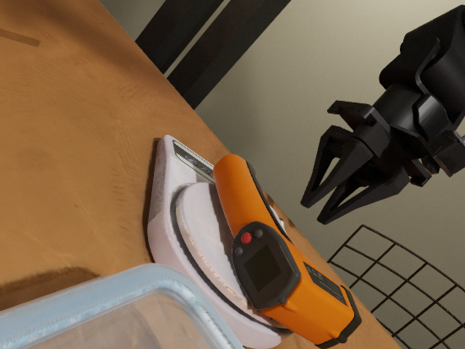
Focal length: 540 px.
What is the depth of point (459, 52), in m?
0.50
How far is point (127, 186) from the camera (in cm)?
41.9
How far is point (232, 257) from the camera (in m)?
0.37
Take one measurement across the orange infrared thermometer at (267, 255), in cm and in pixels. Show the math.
Physical size ≈ 13.5 cm
Endpoints: (217, 190), (336, 344)
Size in pixels = sqrt((336 - 217)^2 + (344 - 190)^2) = 195 px
